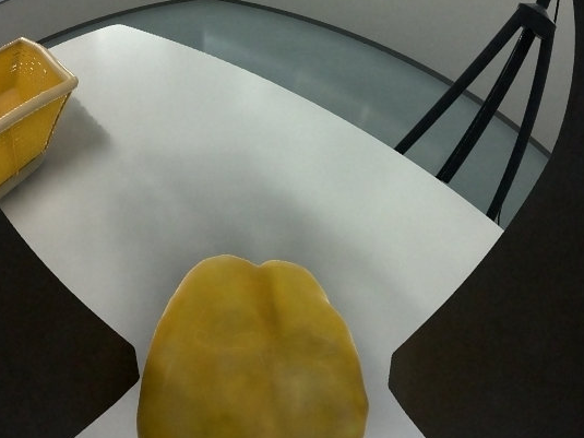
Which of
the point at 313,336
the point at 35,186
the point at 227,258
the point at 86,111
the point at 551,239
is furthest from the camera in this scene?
the point at 86,111

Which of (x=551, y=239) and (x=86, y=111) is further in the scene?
(x=86, y=111)

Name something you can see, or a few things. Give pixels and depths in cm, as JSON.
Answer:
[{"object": "yellow bell pepper", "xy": [206, 399], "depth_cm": 5.2}]

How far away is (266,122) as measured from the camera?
23.8cm

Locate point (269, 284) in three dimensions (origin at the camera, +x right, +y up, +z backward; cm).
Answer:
(-0.8, -2.2, -9.2)

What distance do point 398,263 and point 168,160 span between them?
18.0 centimetres

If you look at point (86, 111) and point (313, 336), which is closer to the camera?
point (313, 336)

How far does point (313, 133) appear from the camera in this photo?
23.9 centimetres

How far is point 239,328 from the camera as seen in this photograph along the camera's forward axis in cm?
7.0

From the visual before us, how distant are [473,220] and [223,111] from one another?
248 millimetres

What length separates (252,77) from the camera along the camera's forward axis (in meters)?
0.29

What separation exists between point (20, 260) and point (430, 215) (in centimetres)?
23.2

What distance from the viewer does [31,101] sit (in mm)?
102

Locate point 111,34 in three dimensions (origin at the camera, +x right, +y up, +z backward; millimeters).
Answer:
(-356, 362, -378)

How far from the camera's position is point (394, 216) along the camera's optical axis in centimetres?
19.4

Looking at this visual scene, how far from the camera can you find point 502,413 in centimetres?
2.5

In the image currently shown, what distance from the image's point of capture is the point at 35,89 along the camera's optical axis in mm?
171

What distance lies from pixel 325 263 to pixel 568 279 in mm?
143
